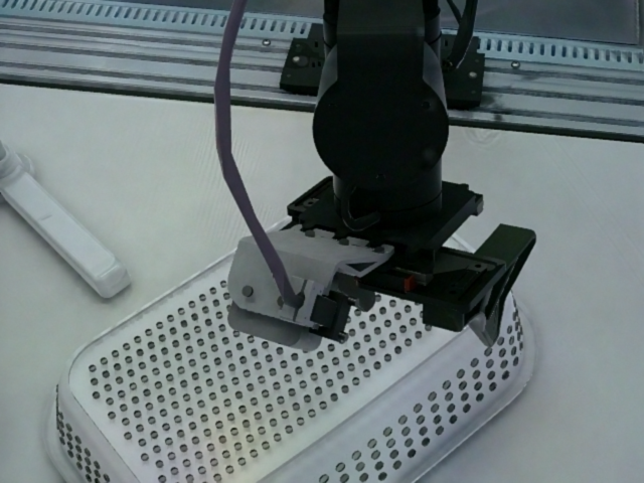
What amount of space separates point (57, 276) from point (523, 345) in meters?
0.41

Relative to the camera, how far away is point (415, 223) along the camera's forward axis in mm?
509

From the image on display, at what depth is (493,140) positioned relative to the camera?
94.9 cm

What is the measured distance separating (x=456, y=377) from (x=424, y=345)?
36 millimetres

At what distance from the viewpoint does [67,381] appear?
0.71 metres

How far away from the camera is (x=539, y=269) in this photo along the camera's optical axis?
850 mm

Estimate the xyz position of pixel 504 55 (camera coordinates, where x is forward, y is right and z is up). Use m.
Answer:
(1.022, 0.188, 0.191)

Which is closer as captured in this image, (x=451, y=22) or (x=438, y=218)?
(x=438, y=218)

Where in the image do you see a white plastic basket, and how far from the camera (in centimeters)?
(90, 417), 68.5 centimeters

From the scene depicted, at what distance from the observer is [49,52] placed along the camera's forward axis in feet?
3.47

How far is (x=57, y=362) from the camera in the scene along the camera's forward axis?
81.6 centimetres

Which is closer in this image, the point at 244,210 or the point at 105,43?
the point at 244,210

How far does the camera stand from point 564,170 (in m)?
0.92

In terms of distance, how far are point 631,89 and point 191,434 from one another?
57.3cm

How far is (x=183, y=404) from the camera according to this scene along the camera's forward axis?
0.69 meters

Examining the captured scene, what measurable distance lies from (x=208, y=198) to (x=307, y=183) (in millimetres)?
93

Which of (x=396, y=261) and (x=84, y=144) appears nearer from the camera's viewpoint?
(x=396, y=261)

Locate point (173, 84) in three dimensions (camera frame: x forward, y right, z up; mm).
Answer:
(1017, -152, 161)
